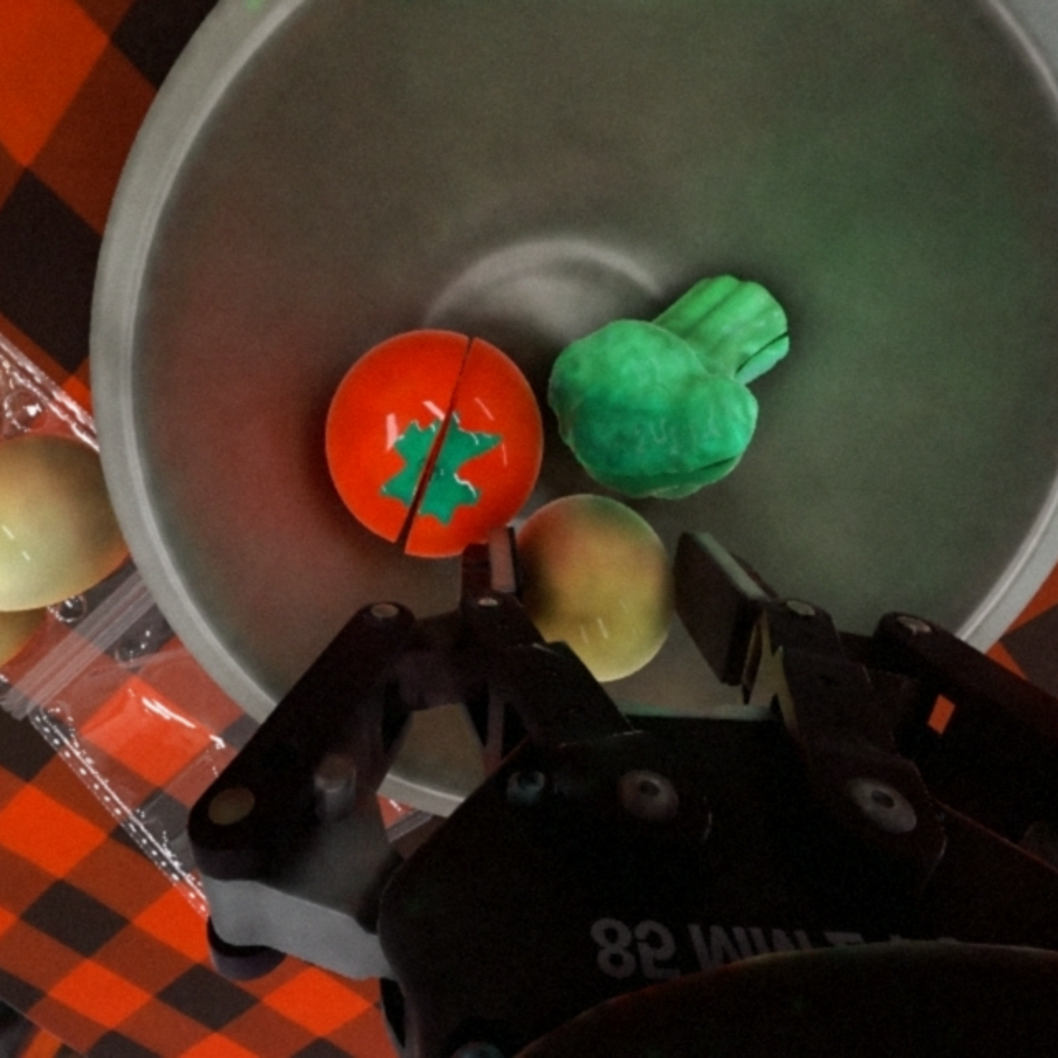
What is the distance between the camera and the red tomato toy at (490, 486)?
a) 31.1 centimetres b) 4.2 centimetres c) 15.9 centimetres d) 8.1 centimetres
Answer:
c
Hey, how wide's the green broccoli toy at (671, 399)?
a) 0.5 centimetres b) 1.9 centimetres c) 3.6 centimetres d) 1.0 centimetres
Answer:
c
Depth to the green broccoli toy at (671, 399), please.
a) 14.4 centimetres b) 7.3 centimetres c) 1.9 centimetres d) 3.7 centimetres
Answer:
a
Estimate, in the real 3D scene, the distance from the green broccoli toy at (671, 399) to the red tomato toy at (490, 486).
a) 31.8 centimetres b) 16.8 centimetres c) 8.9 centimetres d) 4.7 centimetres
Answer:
d
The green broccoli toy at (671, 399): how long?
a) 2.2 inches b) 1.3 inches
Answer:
a
